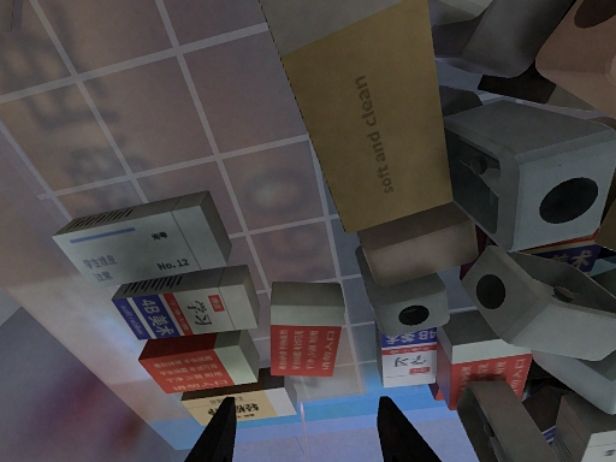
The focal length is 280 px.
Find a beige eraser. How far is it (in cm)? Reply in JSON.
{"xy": [361, 75], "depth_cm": 5.0}
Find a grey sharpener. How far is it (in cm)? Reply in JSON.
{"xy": [508, 443], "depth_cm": 8.4}
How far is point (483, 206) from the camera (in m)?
0.061
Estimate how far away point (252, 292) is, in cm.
10.4
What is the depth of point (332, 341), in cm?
10.7
